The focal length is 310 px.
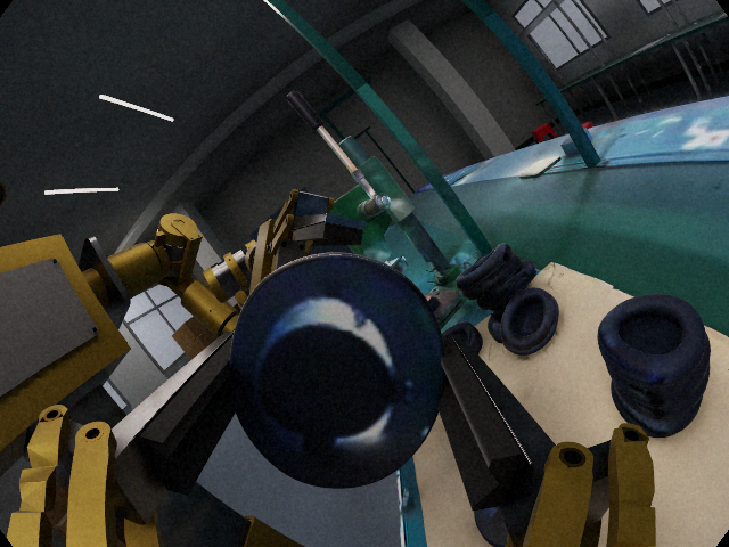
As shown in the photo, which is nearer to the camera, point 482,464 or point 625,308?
point 482,464

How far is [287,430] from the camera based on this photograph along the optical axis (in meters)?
0.098

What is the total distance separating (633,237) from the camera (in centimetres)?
34.8

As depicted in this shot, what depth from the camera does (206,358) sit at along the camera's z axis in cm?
9.4

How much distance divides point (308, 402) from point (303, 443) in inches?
0.69

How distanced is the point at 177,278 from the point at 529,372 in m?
0.758

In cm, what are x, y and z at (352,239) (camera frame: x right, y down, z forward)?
(-0.6, -1.6, 15.0)

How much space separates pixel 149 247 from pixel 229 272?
0.282m

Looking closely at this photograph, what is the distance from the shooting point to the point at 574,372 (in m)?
0.266

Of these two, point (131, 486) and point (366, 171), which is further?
point (366, 171)

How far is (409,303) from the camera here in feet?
0.329

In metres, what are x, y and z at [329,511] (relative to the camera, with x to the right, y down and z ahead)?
(-0.173, 1.180, 1.201)

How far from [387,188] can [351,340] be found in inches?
20.13

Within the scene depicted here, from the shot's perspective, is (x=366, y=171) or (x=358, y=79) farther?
(x=358, y=79)

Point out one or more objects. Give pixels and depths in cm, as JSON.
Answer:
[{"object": "ear cushion", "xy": [656, 432], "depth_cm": 13.4}, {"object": "dark blue padded ring", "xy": [521, 328], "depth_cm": 36.8}]

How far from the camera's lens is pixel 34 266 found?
0.272m

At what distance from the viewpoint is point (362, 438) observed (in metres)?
0.100

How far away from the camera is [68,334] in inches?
11.35
